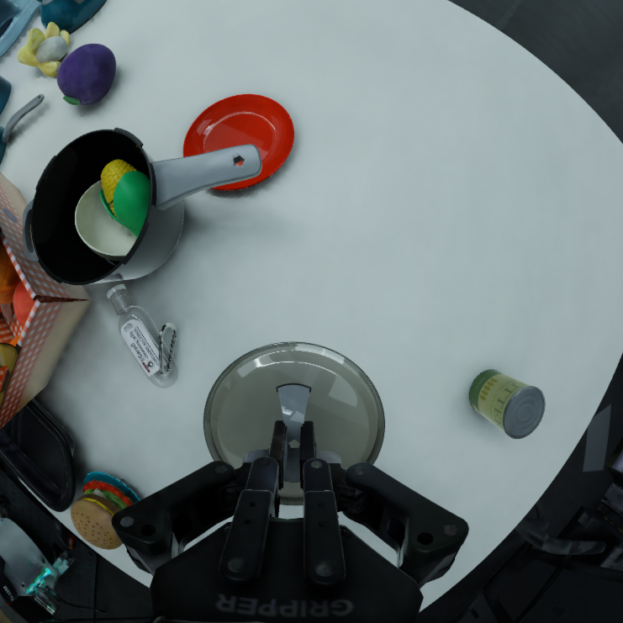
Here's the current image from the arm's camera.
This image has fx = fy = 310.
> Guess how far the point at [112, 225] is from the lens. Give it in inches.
8.8
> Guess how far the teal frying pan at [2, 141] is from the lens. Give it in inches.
9.1
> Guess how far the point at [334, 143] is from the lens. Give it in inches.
9.4
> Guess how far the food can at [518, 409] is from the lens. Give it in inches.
7.4
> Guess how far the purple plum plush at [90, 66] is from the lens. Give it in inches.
7.4
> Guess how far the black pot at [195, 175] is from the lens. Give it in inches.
6.8
